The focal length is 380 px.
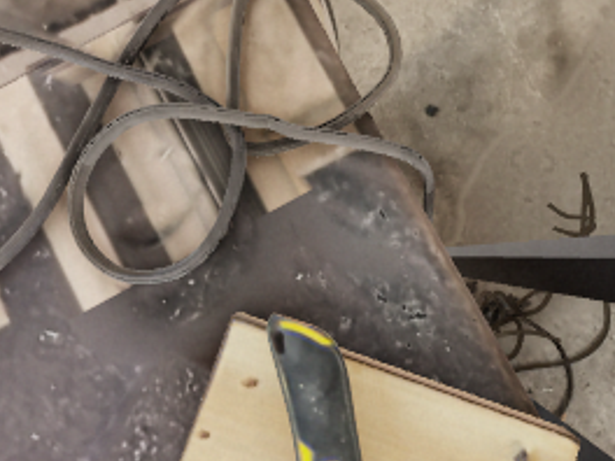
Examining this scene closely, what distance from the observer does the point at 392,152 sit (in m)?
0.232

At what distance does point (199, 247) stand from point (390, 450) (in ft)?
0.553

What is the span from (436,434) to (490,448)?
0.032 m

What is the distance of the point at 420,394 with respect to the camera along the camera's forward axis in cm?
21.9

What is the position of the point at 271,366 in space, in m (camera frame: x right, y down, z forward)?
(-0.019, 0.081, 0.228)

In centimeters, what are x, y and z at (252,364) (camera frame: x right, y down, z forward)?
(-3.0, 8.0, 22.9)

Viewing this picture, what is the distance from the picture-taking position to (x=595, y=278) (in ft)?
1.188

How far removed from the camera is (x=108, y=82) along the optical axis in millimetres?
258

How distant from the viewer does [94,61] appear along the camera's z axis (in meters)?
0.251

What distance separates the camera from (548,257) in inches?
16.82

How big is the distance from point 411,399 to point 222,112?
0.678 feet

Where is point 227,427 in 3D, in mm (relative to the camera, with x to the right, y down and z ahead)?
(-45, 116, 228)

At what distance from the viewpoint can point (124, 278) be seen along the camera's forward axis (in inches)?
9.72

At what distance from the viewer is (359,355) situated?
0.237 meters

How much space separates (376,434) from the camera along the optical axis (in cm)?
22.0
